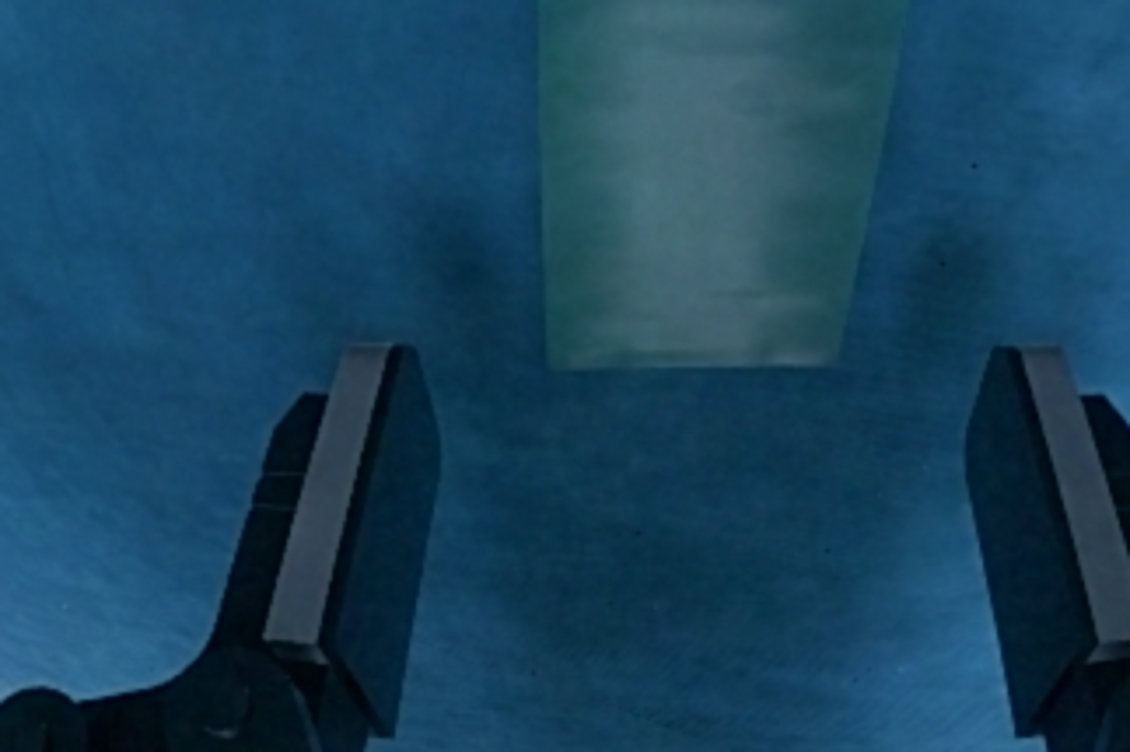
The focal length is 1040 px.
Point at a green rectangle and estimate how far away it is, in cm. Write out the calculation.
Pixel: (736, 257)
Edges: (539, 141), (881, 141)
Span in pixels = 881 − 539 = 342 px
Real span ≈ 4.6 cm
Depth = focal length × real span / span in pixels = 1040 × 4.6 / 342 = 14.0 cm
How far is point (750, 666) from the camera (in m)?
0.25
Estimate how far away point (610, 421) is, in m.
0.18
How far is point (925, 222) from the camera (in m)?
0.15
